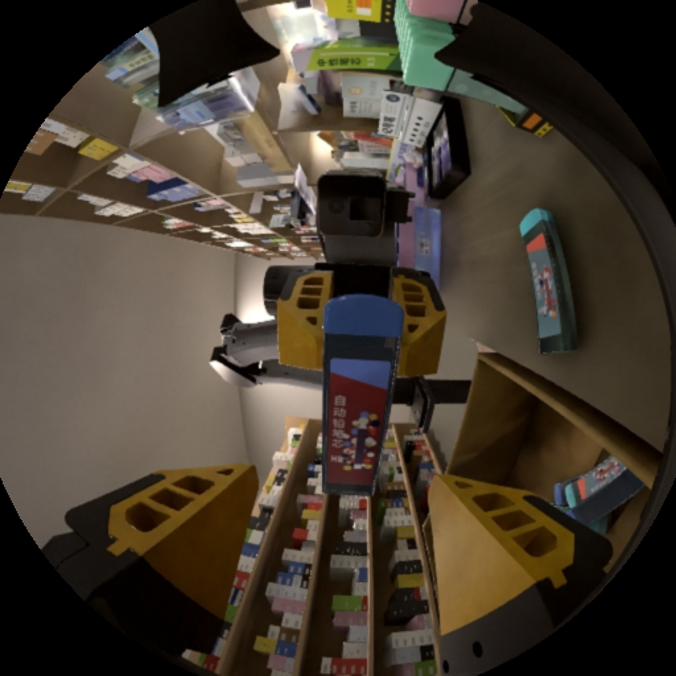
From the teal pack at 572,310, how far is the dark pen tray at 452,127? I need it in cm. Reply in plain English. approx 31 centimetres
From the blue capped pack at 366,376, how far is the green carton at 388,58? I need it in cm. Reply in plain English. approx 46 centimetres
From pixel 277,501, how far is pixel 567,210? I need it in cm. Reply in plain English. approx 201 centimetres
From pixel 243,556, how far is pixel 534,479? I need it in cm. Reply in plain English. approx 161 centimetres
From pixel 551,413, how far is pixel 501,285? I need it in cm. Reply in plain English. approx 20 centimetres
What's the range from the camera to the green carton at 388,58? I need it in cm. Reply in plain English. Maybe 20 centimetres.
